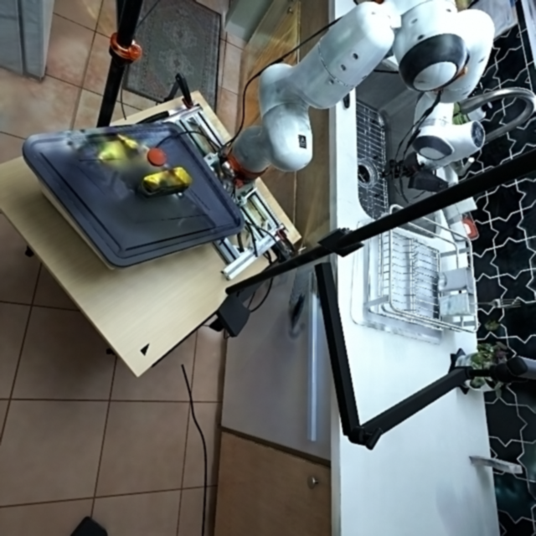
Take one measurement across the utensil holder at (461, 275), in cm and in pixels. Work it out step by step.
Physical size: about 15.4 cm
Edge pixels: (456, 269), (459, 316)
Size in the image = sqrt((459 - 456)^2 + (316 - 269)^2) = 47 px
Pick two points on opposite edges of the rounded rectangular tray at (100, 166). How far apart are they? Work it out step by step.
Physical size: about 36.5 cm
Edge pixels: (56, 209), (206, 162)
Size in the image = sqrt((206 - 56)^2 + (209 - 162)^2) = 157 px
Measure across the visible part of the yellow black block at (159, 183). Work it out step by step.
Physical size: about 11.7 cm
Edge pixels: (138, 188), (190, 177)
Size in the image = sqrt((190 - 138)^2 + (188 - 177)^2) = 53 px
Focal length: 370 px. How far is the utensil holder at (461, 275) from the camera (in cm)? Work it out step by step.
Distance = focal length * physical size / size in the image = 370 * 15.4 / 47 = 121.2 cm
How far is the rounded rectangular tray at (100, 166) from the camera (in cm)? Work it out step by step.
Distance = focal length * physical size / size in the image = 370 * 36.5 / 157 = 86.0 cm
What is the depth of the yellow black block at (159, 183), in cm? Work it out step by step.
Distance = focal length * physical size / size in the image = 370 * 11.7 / 53 = 81.7 cm
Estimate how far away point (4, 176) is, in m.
0.878
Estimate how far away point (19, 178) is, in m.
0.893
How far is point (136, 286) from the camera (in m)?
0.972
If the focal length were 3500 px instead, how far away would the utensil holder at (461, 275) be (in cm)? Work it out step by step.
Distance = focal length * physical size / size in the image = 3500 * 15.4 / 47 = 1146.8 cm
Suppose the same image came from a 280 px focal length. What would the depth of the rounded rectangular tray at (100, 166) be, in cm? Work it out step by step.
Distance = focal length * physical size / size in the image = 280 * 36.5 / 157 = 65.1 cm
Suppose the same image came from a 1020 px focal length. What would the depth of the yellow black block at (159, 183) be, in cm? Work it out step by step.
Distance = focal length * physical size / size in the image = 1020 * 11.7 / 53 = 225.2 cm
